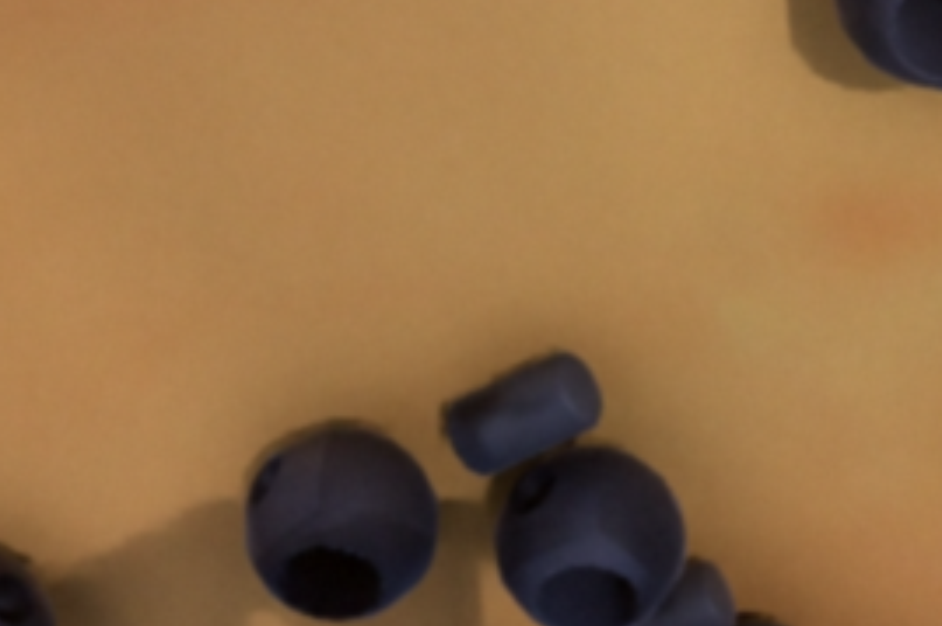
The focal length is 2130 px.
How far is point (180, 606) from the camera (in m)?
0.22
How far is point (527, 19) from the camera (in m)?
0.17
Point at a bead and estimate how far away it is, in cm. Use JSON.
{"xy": [330, 529], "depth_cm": 18.9}
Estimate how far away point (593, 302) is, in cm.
19.2
